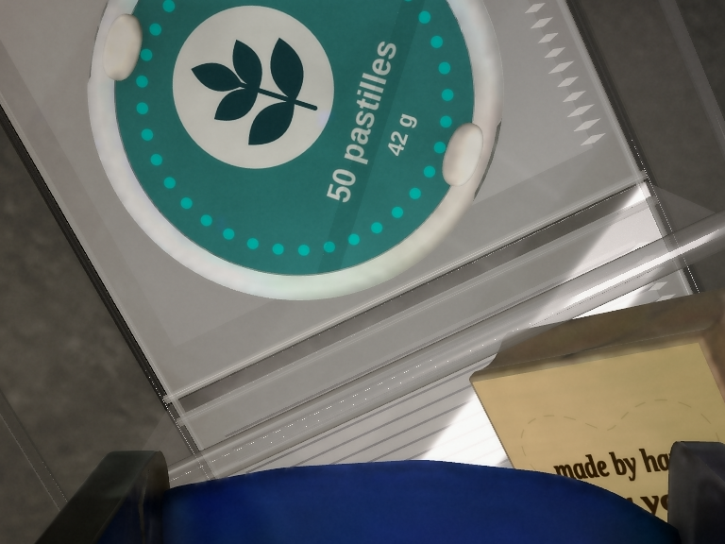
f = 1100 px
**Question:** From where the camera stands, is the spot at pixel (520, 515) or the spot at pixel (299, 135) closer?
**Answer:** The spot at pixel (520, 515)

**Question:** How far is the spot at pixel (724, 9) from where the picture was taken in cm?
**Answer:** Roughly 22.2 centimeters

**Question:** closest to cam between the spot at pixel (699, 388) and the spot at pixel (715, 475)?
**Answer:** The spot at pixel (715, 475)

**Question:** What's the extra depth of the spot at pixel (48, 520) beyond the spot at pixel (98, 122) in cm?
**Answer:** Roughly 4.5 centimeters

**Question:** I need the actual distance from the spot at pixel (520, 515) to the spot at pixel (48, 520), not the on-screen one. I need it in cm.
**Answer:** Roughly 15.2 centimeters

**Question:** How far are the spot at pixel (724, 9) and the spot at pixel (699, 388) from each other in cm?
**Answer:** Roughly 8.0 centimeters

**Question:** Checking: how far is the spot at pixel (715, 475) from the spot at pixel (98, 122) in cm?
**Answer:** Roughly 13.3 centimeters

